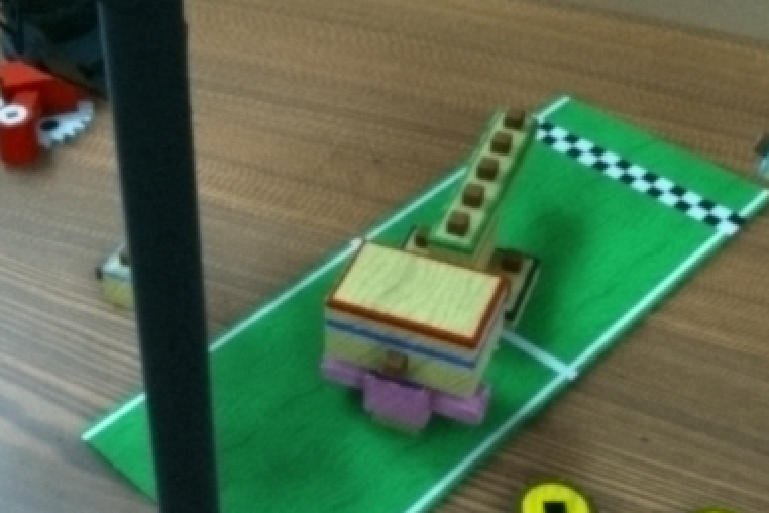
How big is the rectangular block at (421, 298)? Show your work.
Real size ≈ 9.7 cm
Edge pixels: (341, 275), (494, 320)
Size in the image = √((494 - 341)² + (320 - 275)²) = 159 px
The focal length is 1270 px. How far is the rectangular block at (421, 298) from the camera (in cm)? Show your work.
Depth = focal length · real size / size in the image = 1270 · 9.7 / 159 = 77.5 cm
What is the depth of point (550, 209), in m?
0.977
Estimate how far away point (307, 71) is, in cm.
114.5
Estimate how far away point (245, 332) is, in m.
0.882
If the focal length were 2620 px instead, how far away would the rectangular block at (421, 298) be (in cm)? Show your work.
Depth = focal length · real size / size in the image = 2620 · 9.7 / 159 = 159.8 cm
